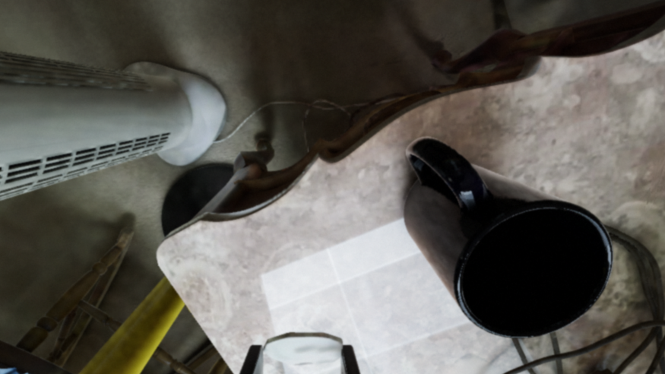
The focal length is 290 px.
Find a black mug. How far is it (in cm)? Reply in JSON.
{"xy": [498, 251], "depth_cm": 22.2}
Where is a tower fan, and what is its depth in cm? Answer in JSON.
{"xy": [25, 102], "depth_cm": 29.8}
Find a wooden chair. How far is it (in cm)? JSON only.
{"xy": [5, 356], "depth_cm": 51.4}
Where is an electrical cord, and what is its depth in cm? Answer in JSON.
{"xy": [623, 238], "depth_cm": 24.4}
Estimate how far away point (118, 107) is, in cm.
43.4
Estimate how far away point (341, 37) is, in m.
0.710
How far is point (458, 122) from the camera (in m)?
0.224
